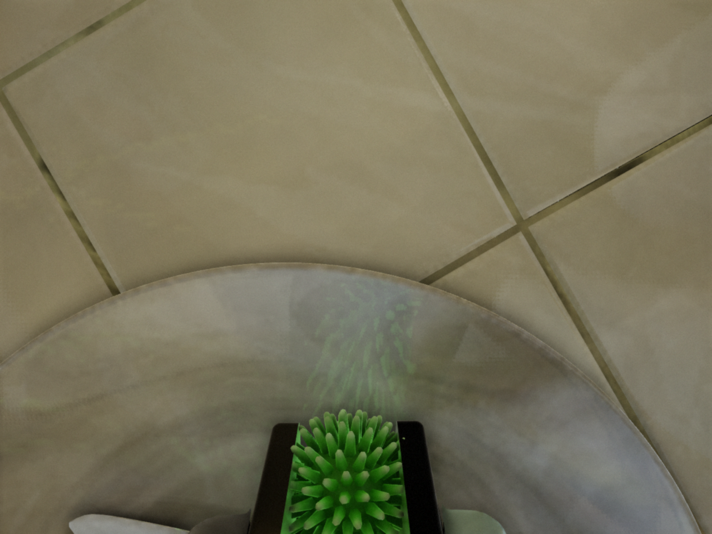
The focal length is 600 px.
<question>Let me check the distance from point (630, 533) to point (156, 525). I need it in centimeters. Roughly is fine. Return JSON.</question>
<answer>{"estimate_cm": 12}</answer>
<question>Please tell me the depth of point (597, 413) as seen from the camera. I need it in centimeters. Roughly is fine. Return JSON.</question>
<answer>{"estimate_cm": 14}</answer>
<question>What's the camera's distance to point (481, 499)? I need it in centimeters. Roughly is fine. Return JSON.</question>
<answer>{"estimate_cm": 16}</answer>
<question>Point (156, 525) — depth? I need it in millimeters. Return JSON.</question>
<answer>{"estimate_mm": 158}</answer>
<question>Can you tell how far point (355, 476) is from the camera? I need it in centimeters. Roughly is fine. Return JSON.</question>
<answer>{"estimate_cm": 13}</answer>
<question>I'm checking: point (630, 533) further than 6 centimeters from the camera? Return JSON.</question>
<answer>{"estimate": true}</answer>
